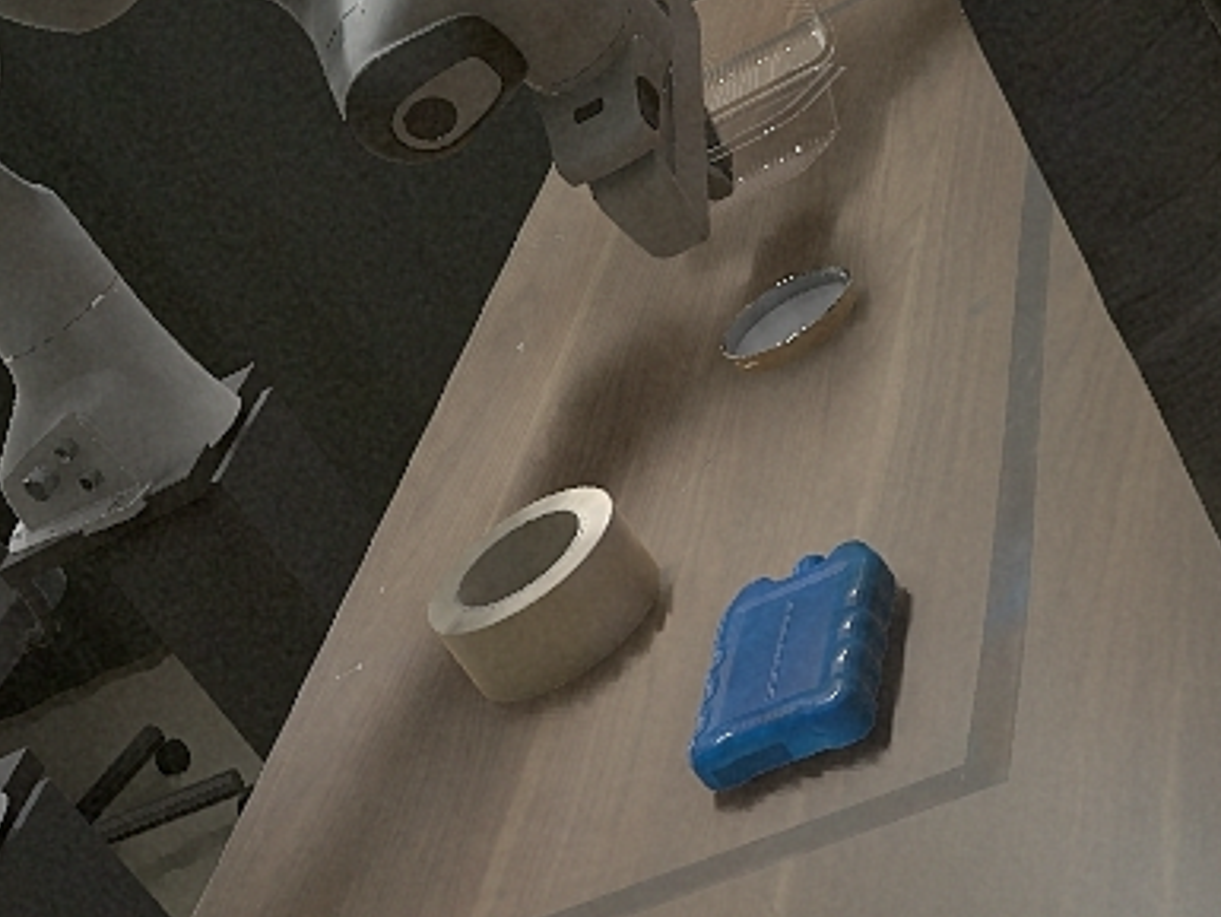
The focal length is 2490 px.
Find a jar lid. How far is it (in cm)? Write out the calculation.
Pixel: (832, 293)
Edge pixels: (732, 358), (849, 280)
Size in the image = √((849 - 732)² + (358 - 280)²) = 141 px
Actual size ≈ 8.2 cm
Distance = focal length × actual size / size in the image = 2490 × 8.2 / 141 = 144.8 cm
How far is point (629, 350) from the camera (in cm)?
160.2
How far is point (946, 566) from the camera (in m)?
1.15
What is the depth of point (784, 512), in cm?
129.1
